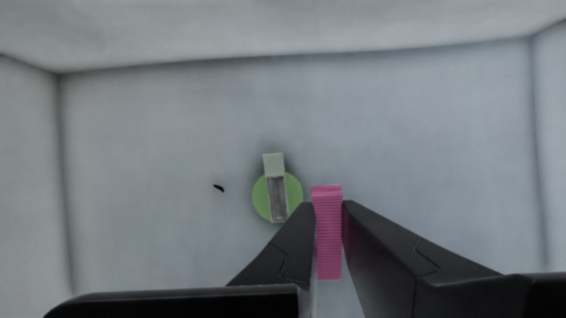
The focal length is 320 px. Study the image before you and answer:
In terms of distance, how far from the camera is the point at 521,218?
154mm

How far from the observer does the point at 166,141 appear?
16.6 cm

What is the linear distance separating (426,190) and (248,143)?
0.300 feet

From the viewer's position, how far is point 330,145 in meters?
0.16

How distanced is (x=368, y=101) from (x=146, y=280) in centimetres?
14.8

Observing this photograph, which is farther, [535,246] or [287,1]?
[535,246]

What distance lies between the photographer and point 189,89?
164mm

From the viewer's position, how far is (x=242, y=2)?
0.09 metres

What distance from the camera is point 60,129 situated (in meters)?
0.17

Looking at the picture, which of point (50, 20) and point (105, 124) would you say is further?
point (105, 124)

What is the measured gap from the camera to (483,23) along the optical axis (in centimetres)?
12.5

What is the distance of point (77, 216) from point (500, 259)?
8.46 inches

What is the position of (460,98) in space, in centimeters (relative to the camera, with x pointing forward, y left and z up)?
(15.6, -8.7, 3.0)

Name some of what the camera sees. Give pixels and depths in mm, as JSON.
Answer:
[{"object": "green hair clip", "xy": [283, 191], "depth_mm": 153}]

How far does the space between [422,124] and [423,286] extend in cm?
11.9

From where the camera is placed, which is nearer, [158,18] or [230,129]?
[158,18]

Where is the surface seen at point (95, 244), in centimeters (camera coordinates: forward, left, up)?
(16.8, 9.9, -4.5)

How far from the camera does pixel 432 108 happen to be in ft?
0.52
